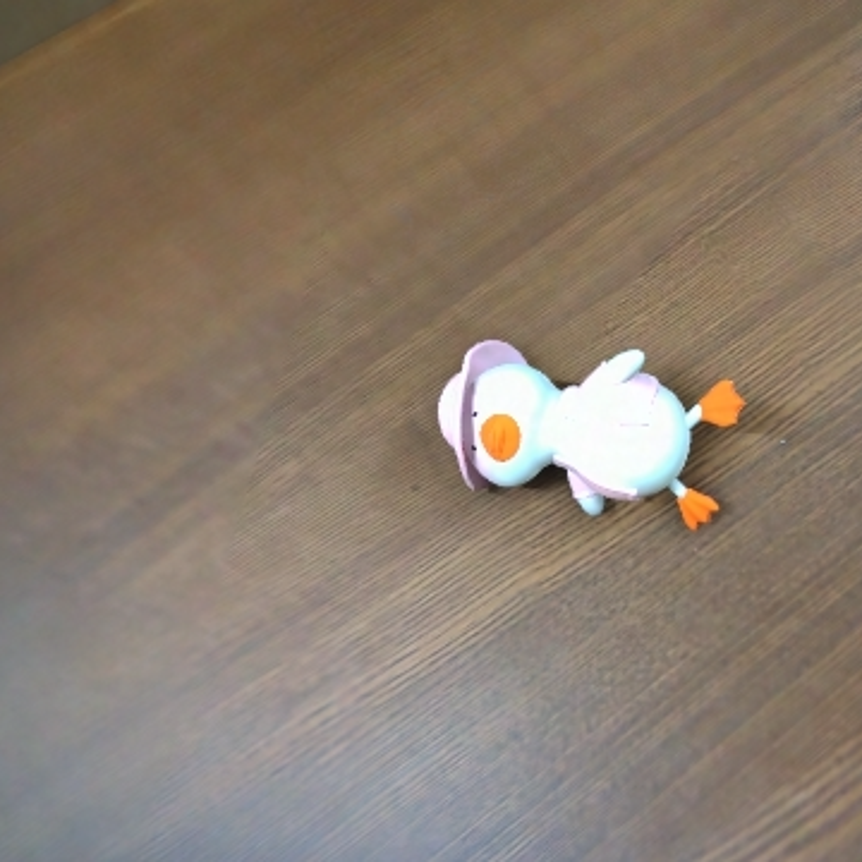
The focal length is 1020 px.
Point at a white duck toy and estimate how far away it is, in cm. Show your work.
Location: (626, 446)
Opposite edges: (440, 396), (689, 447)
Span in pixels = √((689 - 440)² + (447 - 396)²) = 254 px
Real span ≈ 10.6 cm
Depth = focal length × real span / span in pixels = 1020 × 10.6 / 254 = 42.6 cm
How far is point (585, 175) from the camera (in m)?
0.495
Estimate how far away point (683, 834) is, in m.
0.409
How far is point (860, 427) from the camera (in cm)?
45.4
